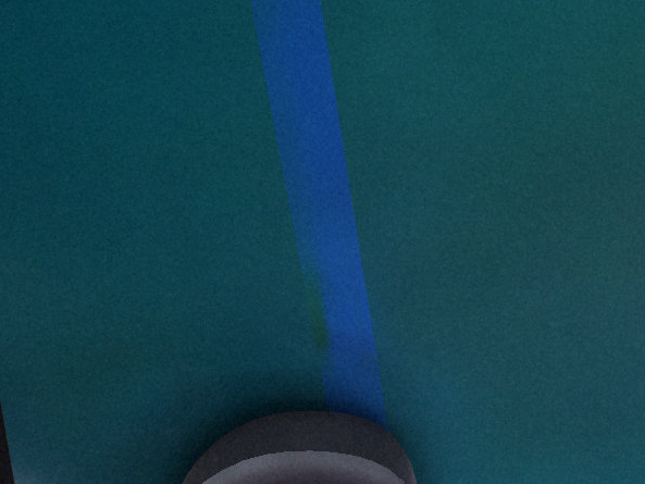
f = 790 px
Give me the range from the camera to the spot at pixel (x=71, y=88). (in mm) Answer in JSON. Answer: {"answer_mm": 156}
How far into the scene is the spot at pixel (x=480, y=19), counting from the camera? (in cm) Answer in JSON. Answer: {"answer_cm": 14.9}
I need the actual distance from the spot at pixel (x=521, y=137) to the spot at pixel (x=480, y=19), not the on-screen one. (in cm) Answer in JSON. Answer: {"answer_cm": 2.5}
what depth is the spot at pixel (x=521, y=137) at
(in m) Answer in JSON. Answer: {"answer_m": 0.159}
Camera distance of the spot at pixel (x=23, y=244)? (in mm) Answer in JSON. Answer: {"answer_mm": 169}
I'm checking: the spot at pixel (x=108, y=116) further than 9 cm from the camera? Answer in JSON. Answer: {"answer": true}
